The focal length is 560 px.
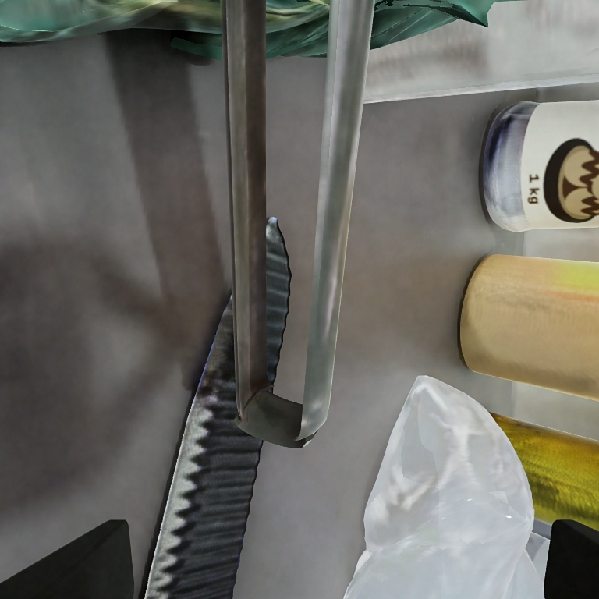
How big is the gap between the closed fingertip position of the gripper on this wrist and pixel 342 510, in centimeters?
19.6

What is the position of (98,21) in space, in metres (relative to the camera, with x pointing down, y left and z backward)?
(-0.058, 0.042, -0.116)

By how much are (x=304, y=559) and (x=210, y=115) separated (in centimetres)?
19.4

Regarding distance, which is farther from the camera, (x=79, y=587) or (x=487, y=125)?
(x=487, y=125)

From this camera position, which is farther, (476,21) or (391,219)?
(391,219)

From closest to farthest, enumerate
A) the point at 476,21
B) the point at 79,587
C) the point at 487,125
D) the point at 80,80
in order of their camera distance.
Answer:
the point at 79,587 → the point at 476,21 → the point at 80,80 → the point at 487,125

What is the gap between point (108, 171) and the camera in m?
0.15

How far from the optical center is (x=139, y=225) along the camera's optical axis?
0.16 meters

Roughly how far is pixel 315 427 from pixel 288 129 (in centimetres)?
11.2

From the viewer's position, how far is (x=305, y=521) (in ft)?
0.82

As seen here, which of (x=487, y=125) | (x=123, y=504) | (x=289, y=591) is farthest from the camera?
(x=487, y=125)

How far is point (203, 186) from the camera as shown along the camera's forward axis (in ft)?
0.59

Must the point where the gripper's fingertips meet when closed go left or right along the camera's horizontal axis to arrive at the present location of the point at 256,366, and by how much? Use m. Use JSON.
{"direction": "left", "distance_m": 0.019}

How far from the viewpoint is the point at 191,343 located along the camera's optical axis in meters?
0.18

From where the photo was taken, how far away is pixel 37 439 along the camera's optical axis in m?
0.15

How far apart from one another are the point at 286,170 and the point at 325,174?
0.10 metres

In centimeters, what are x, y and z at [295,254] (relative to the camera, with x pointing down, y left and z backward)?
(-1.8, 0.1, -22.0)

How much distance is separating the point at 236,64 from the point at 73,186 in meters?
0.06

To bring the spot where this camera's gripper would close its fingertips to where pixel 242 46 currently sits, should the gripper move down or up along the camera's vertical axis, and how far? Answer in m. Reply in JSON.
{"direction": "up", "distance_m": 0.092}

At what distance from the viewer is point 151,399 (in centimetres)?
17.6

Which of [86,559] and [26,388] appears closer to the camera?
[86,559]

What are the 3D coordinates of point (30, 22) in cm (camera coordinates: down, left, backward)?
(-4.3, 4.2, -8.7)

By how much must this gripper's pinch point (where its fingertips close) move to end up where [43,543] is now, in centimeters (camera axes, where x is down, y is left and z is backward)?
(2.7, 7.7, -6.7)

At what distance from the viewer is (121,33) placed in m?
0.15

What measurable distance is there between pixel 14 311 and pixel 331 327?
0.08 meters

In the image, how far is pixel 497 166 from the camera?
0.33m

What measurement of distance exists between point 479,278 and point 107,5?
0.929 ft
